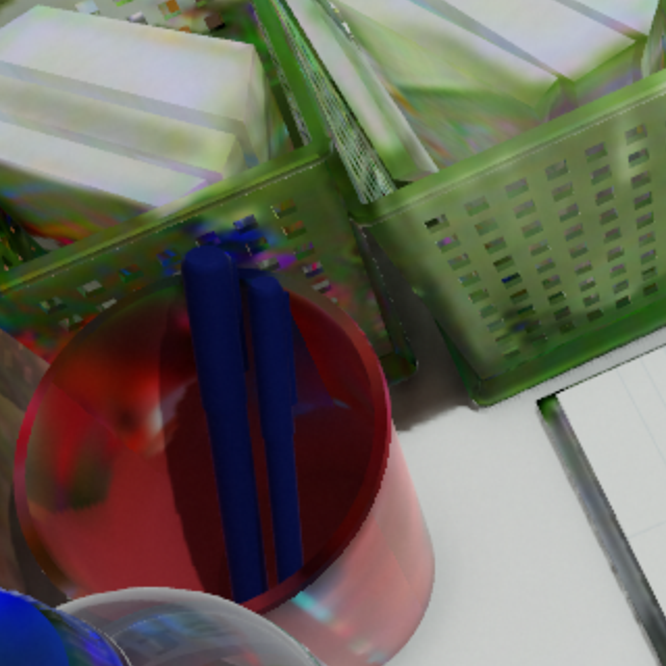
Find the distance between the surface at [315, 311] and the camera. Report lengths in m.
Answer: 0.297 m.
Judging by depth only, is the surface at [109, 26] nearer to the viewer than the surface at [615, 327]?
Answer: Yes.
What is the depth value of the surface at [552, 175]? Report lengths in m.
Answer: 0.301 m.
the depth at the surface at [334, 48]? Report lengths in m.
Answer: 0.307 m.
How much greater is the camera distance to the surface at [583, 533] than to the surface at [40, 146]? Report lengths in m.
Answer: 0.048 m.
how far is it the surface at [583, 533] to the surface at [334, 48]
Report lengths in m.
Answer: 0.155 m.
